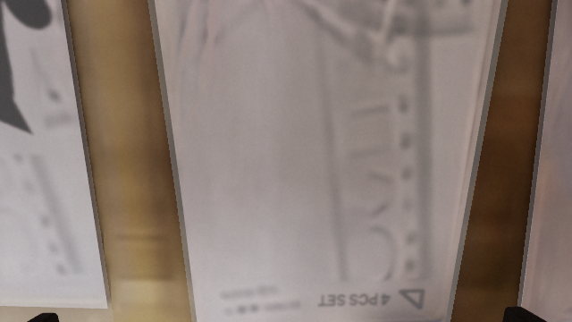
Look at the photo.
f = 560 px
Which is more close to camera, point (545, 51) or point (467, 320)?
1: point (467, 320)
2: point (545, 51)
2
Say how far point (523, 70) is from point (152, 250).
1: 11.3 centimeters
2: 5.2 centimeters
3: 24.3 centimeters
1
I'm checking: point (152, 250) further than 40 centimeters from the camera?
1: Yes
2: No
2
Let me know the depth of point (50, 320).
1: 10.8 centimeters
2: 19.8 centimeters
1
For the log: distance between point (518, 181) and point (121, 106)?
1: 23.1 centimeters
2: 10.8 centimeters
2
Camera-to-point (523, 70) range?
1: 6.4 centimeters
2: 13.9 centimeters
2
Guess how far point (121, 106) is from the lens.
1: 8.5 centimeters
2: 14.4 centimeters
2
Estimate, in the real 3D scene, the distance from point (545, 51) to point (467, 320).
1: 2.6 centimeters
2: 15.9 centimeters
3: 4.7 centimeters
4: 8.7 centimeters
4
